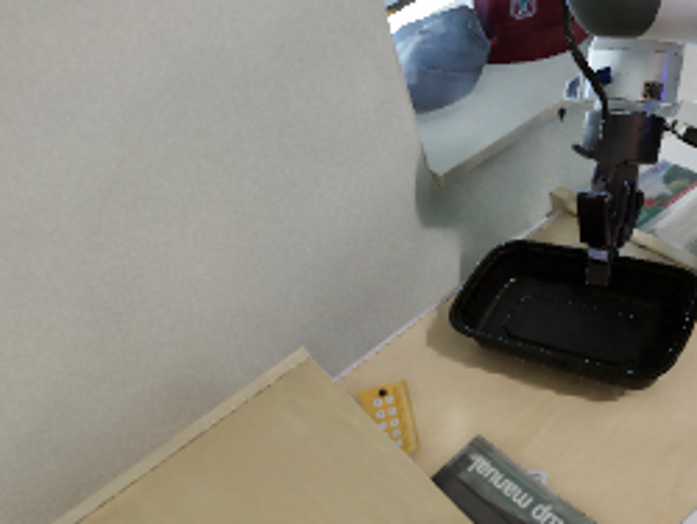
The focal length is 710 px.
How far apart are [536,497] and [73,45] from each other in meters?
0.552

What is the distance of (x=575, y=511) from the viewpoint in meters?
0.592

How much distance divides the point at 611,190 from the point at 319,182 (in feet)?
1.006

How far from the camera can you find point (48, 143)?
633 millimetres

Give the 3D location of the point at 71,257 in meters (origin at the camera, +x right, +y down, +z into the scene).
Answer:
(-0.270, -0.005, 0.690)

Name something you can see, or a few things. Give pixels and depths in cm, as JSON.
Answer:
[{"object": "black container", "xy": [506, 299], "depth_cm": 79.3}]

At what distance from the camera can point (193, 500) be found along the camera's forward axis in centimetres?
66.7

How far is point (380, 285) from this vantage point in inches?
36.02

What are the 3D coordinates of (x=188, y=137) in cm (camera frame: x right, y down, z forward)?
(-15.8, -12.3, 69.7)

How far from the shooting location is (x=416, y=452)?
684 mm

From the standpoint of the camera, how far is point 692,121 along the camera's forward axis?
0.629 metres

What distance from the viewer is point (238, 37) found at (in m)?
0.677

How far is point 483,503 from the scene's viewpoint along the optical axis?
621 millimetres
